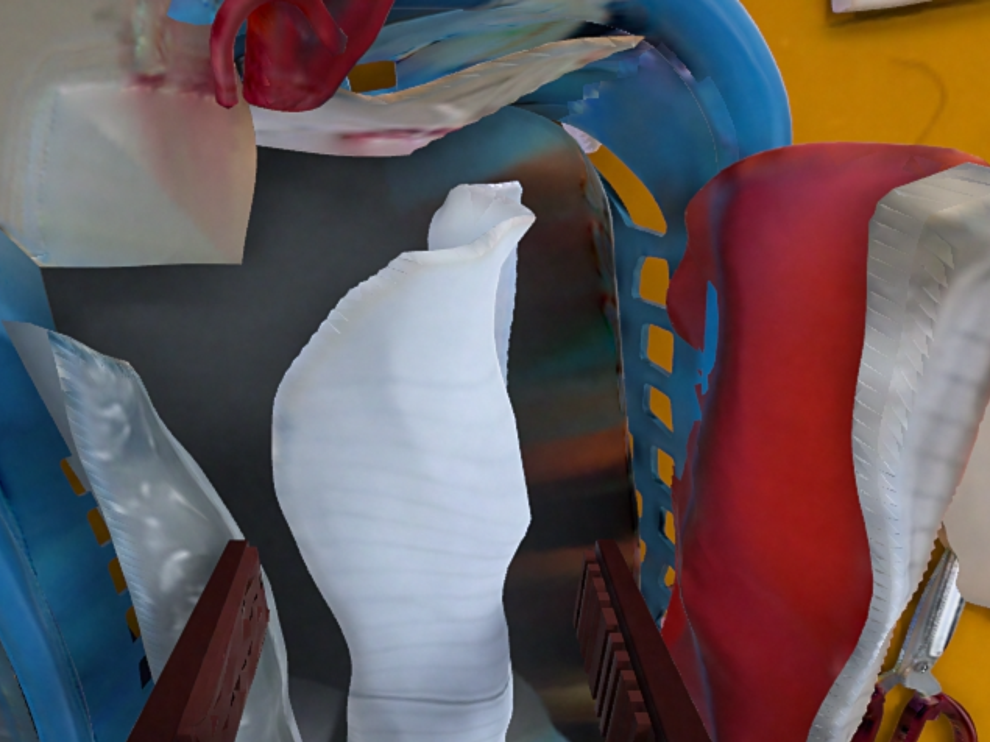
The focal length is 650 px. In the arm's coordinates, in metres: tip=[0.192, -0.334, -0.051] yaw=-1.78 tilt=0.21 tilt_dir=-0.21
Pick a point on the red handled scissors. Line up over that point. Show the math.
Red handled scissors: at (934, 635)
Going straight down, the gripper lands at: (424, 516)
Offset right in the picture ≈ 0.211 m
Offset up in the picture ≈ -0.090 m
Picture right, in the arm's axes = (cos(yaw), sin(yaw)) = (cos(-1.78), sin(-1.78)) = (-0.208, -0.978)
Picture up, in the arm's axes = (-sin(yaw), cos(yaw)) = (0.978, -0.208)
Move = offset right × picture right + offset up × picture up = 0.211 × (-0.208, -0.978) + (-0.090) × (0.978, -0.208) = (-0.132, -0.188) m
Goal = tip + move = (0.192, -0.334) + (-0.132, -0.188) = (0.060, -0.522) m
Distance to move = √((-0.132)² + (-0.188)²) = 0.230 m
Lined up already (within 0.02 m)? 0.230 ≥ 0.02, so no
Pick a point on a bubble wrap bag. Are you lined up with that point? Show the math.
Bubble wrap bag: at (164, 538)
Going straight down, the gripper lands at: (424, 516)
Offset right in the picture ≈ -0.056 m
Offset up in the picture ≈ 0.009 m (measured in the arm's xy plane; from this camera angle, the point appears below the landing spot)
Picture right, in the arm's axes = (cos(yaw), sin(yaw)) = (cos(-1.78), sin(-1.78)) = (-0.208, -0.978)
Picture up, in the arm's axes = (-sin(yaw), cos(yaw)) = (0.978, -0.208)
Move = offset right × picture right + offset up × picture up = -0.056 × (-0.208, -0.978) + 0.009 × (0.978, -0.208) = (0.020, 0.053) m
Goal = tip + move = (0.192, -0.334) + (0.020, 0.053) = (0.212, -0.281) m
Distance to move = √(0.020² + 0.053²) = 0.057 m
Lined up (within 0.02 m)? 0.057 ≥ 0.02, so no
